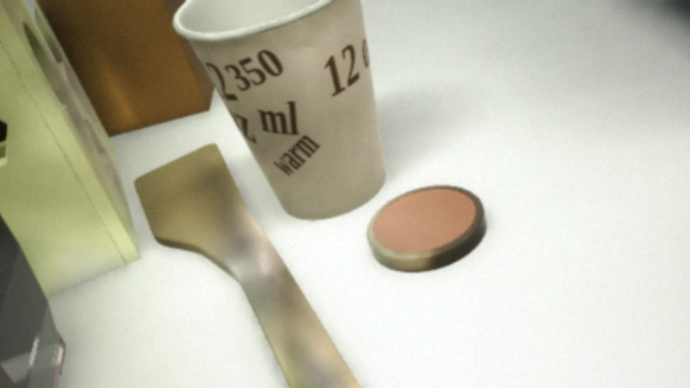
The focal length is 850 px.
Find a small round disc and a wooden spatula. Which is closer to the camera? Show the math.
Small round disc: at (433, 227), depth ≈ 39.4 cm
Wooden spatula: at (217, 212), depth ≈ 45.3 cm
Compare the depths: 39.4 < 45.3
Answer: small round disc
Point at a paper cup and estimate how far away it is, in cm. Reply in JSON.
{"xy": [305, 52], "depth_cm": 37.3}
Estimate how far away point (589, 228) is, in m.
0.382
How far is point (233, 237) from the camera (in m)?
0.428
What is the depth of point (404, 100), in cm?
52.0
